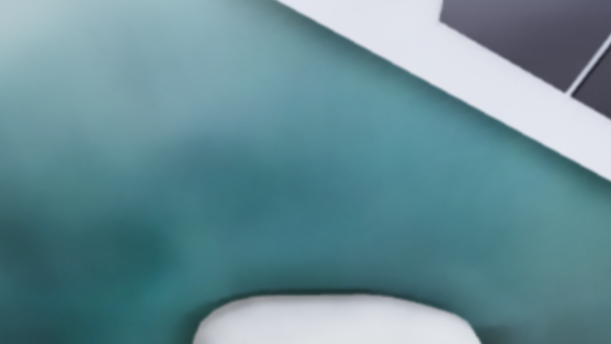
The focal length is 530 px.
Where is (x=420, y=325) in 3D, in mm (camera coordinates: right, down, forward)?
(24, 32, 106)

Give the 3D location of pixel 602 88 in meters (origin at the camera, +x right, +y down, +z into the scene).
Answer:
(0.049, -0.014, 0.086)

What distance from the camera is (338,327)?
0.346ft

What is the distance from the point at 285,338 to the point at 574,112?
0.228ft

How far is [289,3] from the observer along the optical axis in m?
0.086

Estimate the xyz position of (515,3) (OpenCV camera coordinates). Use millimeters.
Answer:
(33, -26, 82)

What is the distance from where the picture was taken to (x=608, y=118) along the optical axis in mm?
88

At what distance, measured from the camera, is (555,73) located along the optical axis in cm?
8.6

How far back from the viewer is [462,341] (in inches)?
4.20

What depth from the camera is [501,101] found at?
0.090m

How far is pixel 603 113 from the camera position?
8.8 centimetres

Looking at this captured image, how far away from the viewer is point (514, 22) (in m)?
0.083

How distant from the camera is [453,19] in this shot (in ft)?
0.274
